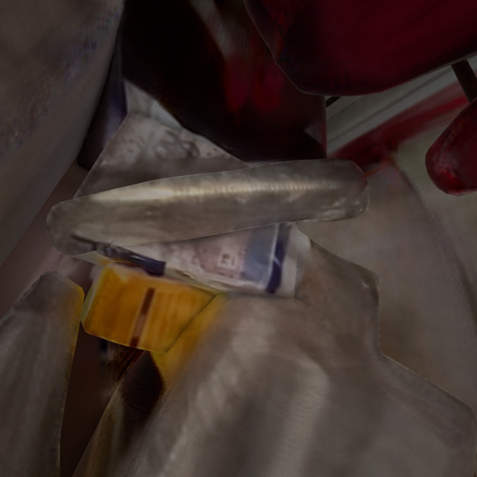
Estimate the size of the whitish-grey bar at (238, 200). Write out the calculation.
Physical span ~ 40.3 cm
Opposite edges: (46, 225), (367, 184)
Span in pixels = sqrt((367 - 46)**2 + (225 - 184)**2) = 324 px
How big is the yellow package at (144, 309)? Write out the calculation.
Physical span ~ 14.9 cm
Opposite edges: (88, 291), (188, 324)
Span in pixels = sqrt((188 - 88)**2 + (324 - 291)**2) = 105 px
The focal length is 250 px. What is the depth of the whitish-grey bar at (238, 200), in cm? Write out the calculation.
Distance = focal length * physical span / span in pixels = 250 * 40.3 / 324 = 31.1 cm
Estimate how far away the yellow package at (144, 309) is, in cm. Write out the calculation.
Distance = focal length * physical span / span in pixels = 250 * 14.9 / 105 = 35.5 cm
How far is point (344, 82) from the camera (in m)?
0.179
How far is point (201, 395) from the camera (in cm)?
25.8
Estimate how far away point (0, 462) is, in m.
0.191
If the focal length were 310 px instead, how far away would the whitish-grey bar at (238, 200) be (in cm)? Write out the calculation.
Distance = focal length * physical span / span in pixels = 310 * 40.3 / 324 = 38.6 cm
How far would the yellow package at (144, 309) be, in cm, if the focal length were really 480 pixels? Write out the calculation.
Distance = focal length * physical span / span in pixels = 480 * 14.9 / 105 = 68.1 cm
